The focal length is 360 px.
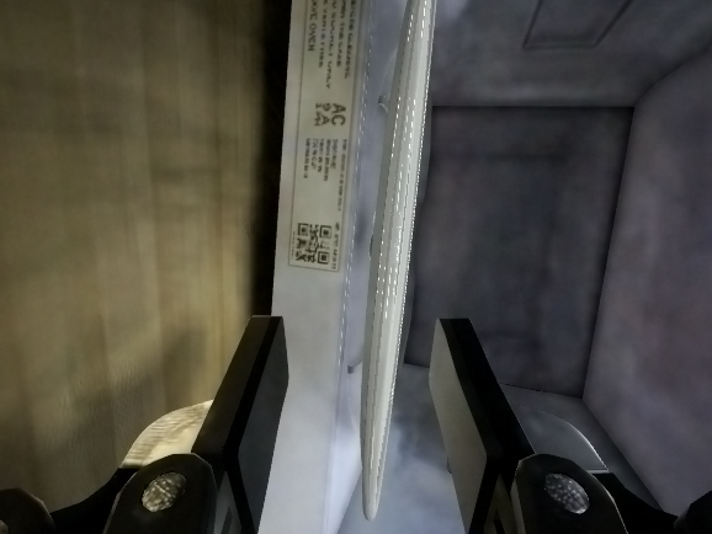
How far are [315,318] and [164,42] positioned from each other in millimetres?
103

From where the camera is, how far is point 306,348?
14.5cm

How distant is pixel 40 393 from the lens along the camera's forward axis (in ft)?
0.273

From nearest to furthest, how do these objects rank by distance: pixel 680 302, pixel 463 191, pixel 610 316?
pixel 680 302 < pixel 610 316 < pixel 463 191

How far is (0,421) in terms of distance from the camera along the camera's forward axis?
3.00 inches

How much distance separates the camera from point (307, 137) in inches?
5.33

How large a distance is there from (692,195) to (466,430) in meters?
0.250

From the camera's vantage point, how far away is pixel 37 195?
0.252 ft

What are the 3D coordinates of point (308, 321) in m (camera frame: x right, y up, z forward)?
(-0.019, -0.022, 0.143)

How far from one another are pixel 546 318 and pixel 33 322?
396 mm

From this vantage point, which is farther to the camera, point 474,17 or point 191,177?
point 474,17

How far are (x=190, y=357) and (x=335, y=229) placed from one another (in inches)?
2.84

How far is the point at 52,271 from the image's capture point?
0.269ft

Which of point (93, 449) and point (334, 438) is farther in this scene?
point (334, 438)

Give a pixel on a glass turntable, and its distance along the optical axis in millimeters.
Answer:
[384,306], 70 millimeters

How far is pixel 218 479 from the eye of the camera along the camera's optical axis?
0.173ft

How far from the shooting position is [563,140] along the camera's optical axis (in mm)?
341

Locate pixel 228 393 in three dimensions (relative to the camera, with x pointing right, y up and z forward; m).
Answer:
(-0.023, -0.022, 0.063)
